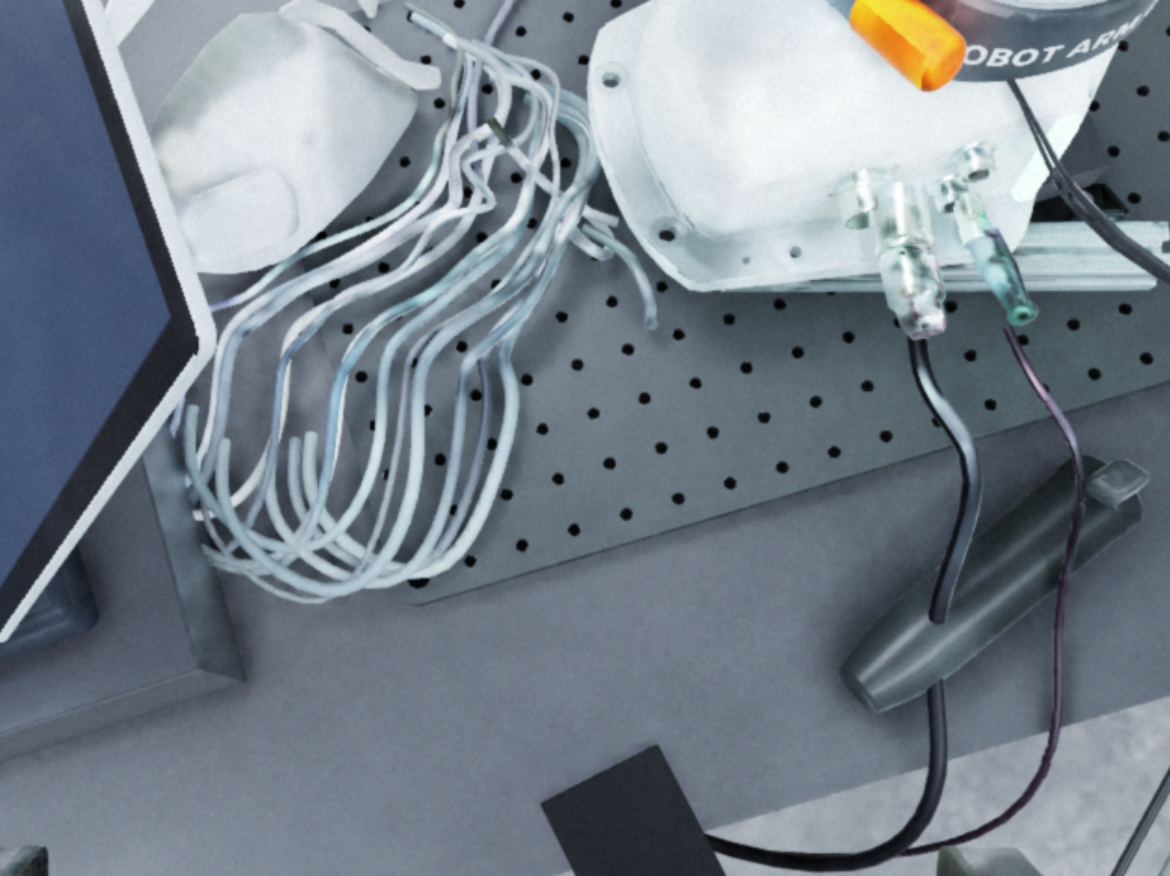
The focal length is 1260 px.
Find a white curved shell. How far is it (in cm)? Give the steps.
Pixel: (300, 104)
Edges: (185, 72), (355, 198)
Span in the image = √((355 - 185)² + (198 - 72)²) = 212 px
Physical span ≈ 9.6 cm
Depth = focal length · physical span / span in the image = 1260 · 9.6 / 212 = 57.1 cm
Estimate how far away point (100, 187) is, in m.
0.308
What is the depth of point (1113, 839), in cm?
135.3
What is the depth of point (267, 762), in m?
0.583
